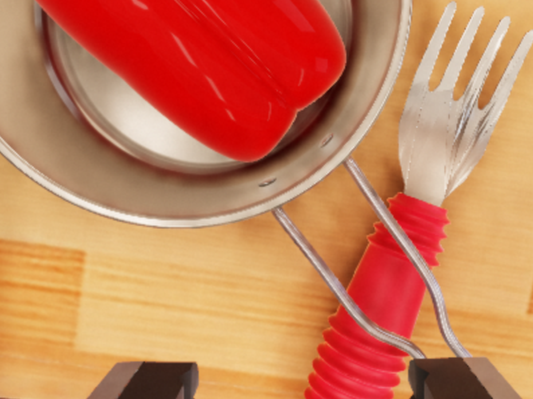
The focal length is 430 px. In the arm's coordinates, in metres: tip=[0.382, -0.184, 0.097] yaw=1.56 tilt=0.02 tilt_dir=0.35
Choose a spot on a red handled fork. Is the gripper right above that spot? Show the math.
Red handled fork: at (438, 168)
Spot straight below the gripper: (301, 300)
Error right in the picture ~ 0.039 m
Error up in the picture ~ 0.041 m
Picture right, in the arm's axes = (cos(yaw), sin(yaw)) = (cos(1.56), sin(1.56)) = (0.011, 1.000)
Picture up, in the arm's axes = (-sin(yaw), cos(yaw)) = (-1.000, 0.011)
Move = error right * picture right + error up * picture up = 0.039 * (0.011, 1.000) + 0.041 * (-1.000, 0.011) = (-0.041, 0.039) m
Goal = tip + move = (0.382, -0.184) + (-0.041, 0.039) = (0.341, -0.145) m
Length of the move = sqrt((-0.041)**2 + 0.039**2) = 0.057 m
Lined up (within 0.02 m)? 0.057 >= 0.02, so no
